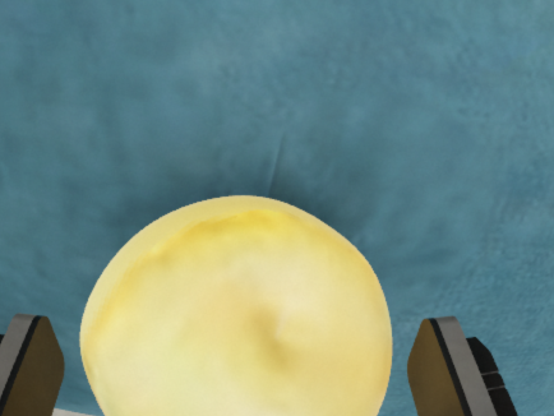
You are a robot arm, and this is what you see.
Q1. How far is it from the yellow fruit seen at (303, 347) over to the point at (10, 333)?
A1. around 62 mm

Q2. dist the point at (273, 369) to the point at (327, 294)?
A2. around 18 mm

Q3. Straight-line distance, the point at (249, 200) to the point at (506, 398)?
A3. around 69 mm

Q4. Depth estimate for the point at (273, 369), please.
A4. around 88 mm

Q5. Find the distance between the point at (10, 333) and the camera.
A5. around 90 mm

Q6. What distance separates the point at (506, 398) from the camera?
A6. around 87 mm

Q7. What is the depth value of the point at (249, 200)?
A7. around 102 mm

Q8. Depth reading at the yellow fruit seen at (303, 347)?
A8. around 92 mm

